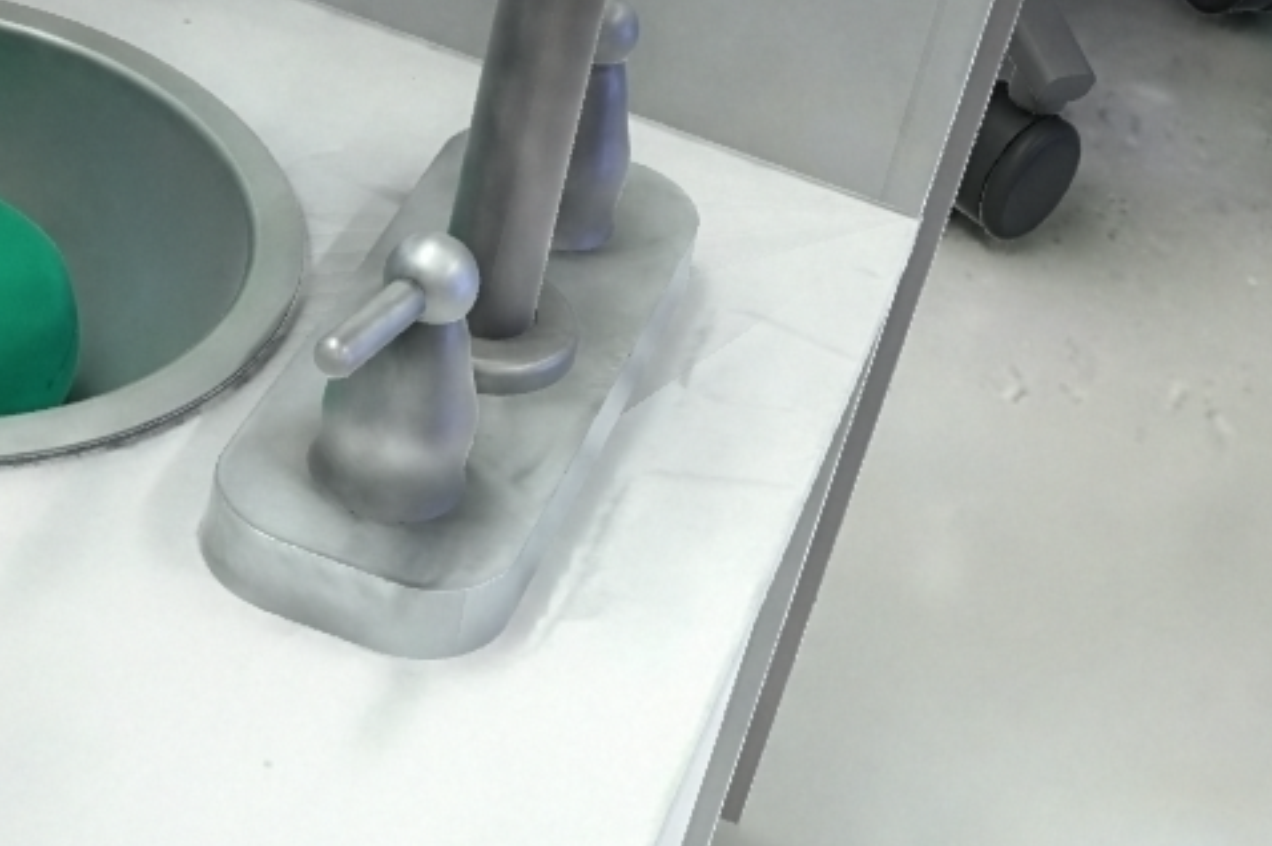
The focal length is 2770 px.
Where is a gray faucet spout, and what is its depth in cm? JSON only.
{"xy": [538, 94], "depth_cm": 49.4}
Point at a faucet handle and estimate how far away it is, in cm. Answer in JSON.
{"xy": [400, 453], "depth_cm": 48.2}
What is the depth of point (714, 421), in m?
0.56
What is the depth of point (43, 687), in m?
0.46
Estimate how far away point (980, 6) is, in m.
0.60
